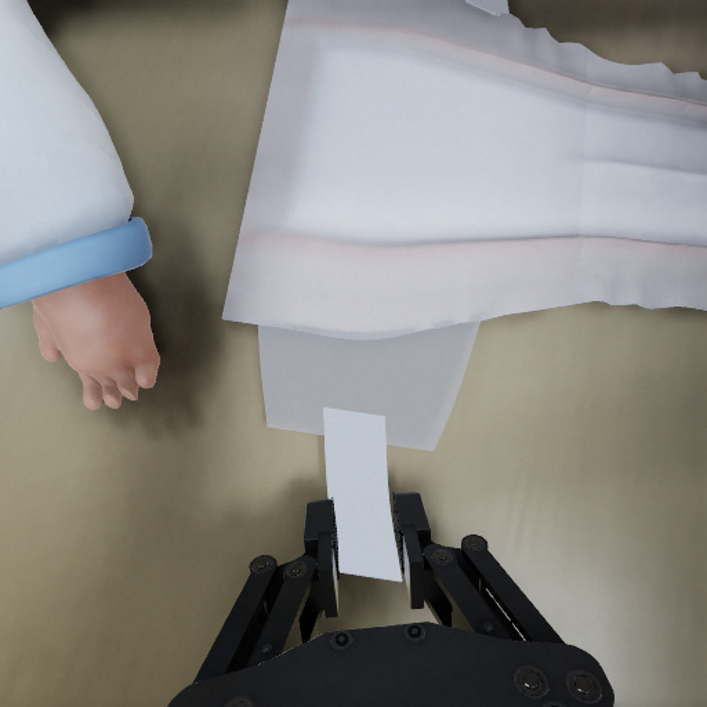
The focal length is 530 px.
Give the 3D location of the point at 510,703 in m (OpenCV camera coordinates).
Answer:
(0.031, 0.069, 0.104)

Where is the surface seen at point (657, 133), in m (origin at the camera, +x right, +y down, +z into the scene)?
(0.123, -0.089, 0.214)

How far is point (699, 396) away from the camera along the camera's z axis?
0.20 meters

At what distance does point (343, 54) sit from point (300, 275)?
0.322ft

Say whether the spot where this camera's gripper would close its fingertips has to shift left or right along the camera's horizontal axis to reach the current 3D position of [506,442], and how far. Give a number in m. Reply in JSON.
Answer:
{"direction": "right", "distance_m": 0.052}

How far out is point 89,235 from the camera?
15.3 centimetres

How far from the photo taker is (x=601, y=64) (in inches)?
8.86

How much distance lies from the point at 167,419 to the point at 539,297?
0.475ft

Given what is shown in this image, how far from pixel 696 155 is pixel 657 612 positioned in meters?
0.17

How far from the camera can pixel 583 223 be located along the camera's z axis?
20.4 centimetres

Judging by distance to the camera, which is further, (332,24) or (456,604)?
(332,24)

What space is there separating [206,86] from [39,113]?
0.09m

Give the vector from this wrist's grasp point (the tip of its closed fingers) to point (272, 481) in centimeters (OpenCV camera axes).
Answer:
(-3.2, -0.6, 1.2)

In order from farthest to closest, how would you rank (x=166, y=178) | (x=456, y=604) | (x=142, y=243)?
(x=166, y=178), (x=142, y=243), (x=456, y=604)

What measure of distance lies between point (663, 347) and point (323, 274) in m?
0.13

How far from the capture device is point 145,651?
0.571ft

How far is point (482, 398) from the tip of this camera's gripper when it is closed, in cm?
5.9

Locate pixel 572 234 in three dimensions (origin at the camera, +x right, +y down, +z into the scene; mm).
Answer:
(85, -46, 204)

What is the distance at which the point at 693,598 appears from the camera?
0.18m

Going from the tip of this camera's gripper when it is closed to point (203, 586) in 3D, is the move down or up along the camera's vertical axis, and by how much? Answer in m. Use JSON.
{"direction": "down", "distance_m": 0.028}

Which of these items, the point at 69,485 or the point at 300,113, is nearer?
the point at 69,485

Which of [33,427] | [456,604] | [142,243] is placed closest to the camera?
[456,604]

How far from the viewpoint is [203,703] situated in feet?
0.35

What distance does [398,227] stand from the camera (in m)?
0.20

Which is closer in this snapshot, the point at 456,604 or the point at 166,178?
the point at 456,604

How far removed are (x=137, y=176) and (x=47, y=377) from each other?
0.283 feet

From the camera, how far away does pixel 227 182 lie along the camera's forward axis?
212mm
